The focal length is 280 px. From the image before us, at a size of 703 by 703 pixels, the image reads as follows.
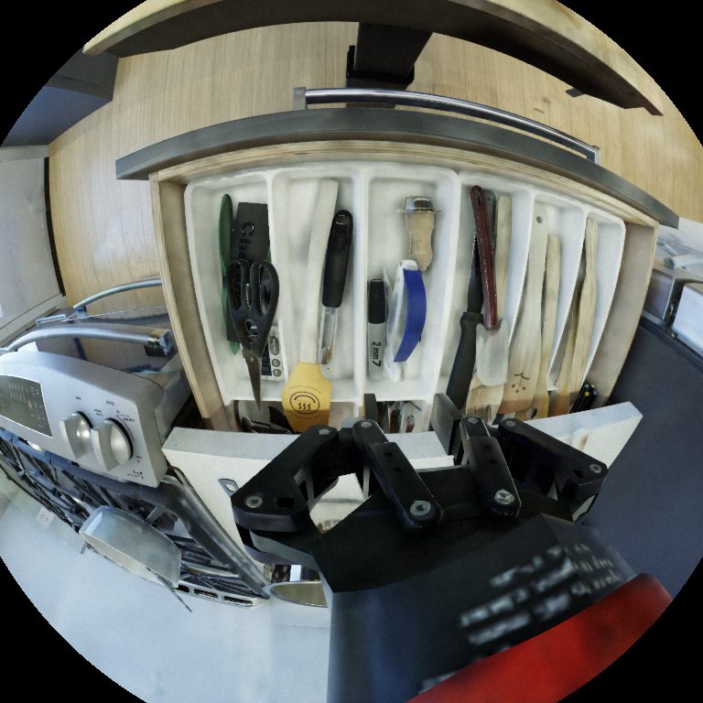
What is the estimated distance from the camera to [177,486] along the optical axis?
26.1 centimetres

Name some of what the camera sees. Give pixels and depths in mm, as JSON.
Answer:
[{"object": "yellow spatula", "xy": [310, 407], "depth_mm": 350}, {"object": "open grey drawer", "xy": [232, 137], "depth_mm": 156}, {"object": "range knob", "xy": [78, 438], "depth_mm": 210}, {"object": "green knife", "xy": [223, 223], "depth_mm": 276}, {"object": "cast iron stove grate", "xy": [171, 502], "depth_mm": 246}]

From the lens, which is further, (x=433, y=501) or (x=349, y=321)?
(x=349, y=321)

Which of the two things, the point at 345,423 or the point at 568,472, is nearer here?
the point at 568,472

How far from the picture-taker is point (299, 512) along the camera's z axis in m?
0.068

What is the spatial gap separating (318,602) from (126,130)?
1.681 m

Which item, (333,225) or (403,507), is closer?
(403,507)

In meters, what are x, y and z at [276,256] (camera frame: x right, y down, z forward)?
(-0.077, -0.097, 0.270)

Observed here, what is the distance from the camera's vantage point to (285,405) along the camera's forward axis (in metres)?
0.351

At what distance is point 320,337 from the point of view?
346 mm

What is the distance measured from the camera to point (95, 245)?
0.915m

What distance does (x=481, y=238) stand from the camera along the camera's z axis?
10.86 inches

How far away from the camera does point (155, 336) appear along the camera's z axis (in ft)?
1.088

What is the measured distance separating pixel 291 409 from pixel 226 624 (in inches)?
28.44

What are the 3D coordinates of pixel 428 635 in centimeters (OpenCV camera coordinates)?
(1.1, 3.9, 2.3)

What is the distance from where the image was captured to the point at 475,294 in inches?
12.07

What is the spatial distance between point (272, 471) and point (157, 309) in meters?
0.660

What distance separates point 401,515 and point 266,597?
2.374ft
